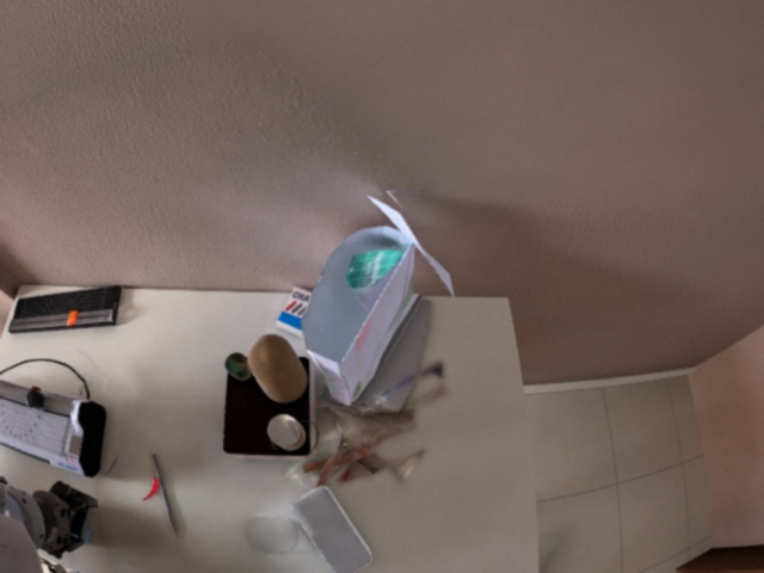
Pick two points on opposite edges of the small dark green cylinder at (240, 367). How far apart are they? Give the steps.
Physical span ≈ 4.4 cm
Edges: (228, 355), (249, 377)
Apparent span = √((249 − 228)² + (377 − 355)²) = 30 px
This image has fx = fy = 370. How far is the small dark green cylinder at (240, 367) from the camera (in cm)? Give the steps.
Distance from the camera = focal length × physical span ÷ apparent span = 370 × 4.4 ÷ 30 = 54.3 cm
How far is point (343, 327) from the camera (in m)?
0.543
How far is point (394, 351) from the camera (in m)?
0.639
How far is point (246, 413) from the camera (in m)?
0.501
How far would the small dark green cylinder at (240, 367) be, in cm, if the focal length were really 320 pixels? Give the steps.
Distance from the camera = focal length × physical span ÷ apparent span = 320 × 4.4 ÷ 30 = 46.9 cm
